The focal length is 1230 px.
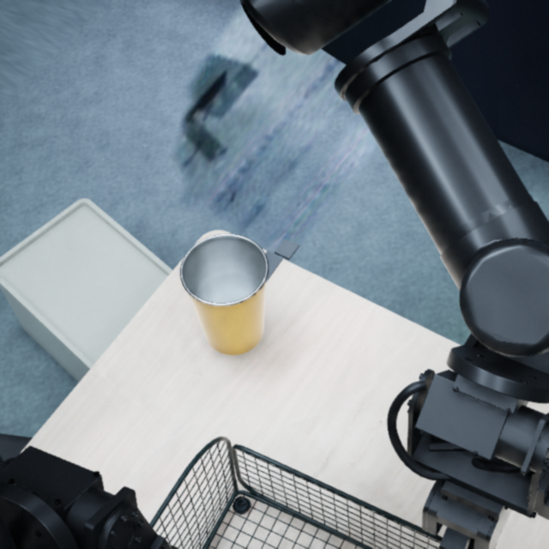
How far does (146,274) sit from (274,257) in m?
0.599

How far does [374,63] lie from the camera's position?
824mm

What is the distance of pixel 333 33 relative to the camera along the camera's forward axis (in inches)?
32.56

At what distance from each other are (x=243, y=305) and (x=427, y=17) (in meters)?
0.436

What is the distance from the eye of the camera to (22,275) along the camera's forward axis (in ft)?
6.246

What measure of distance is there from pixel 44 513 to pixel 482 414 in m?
0.295

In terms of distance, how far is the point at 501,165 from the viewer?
81.5 centimetres

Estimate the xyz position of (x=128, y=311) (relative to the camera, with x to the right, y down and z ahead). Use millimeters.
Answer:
(-220, 56, 1852)

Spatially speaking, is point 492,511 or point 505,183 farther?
point 492,511

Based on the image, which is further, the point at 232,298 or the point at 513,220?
the point at 232,298

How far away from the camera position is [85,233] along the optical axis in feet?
6.378

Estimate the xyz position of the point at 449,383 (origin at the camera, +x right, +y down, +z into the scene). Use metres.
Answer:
(0.117, 0.073, 0.825)

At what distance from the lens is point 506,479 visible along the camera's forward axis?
873mm

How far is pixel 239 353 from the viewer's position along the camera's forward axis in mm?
1254

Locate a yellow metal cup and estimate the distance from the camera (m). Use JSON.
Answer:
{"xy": [222, 304], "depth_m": 1.160}

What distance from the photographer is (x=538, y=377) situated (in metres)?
0.849

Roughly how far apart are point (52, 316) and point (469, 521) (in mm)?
1080

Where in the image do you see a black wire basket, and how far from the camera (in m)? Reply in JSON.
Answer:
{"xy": [239, 508], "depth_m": 1.151}

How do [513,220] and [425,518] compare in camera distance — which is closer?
[513,220]
